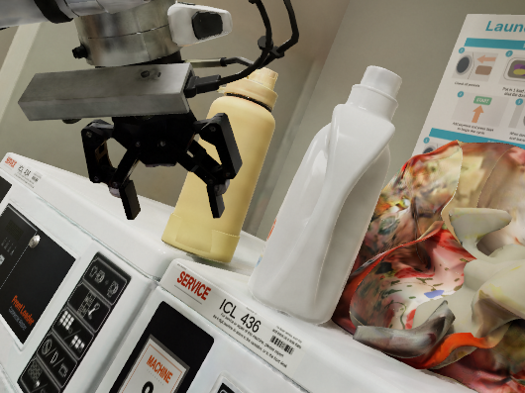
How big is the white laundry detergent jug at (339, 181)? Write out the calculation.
True size ~ 27.3 cm
Edges: (284, 311), (379, 90)
Apparent size = sqrt((379 - 284)**2 + (311 - 90)**2) = 241 px
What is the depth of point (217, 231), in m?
0.72
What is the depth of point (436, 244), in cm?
74.3
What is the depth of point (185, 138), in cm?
53.8
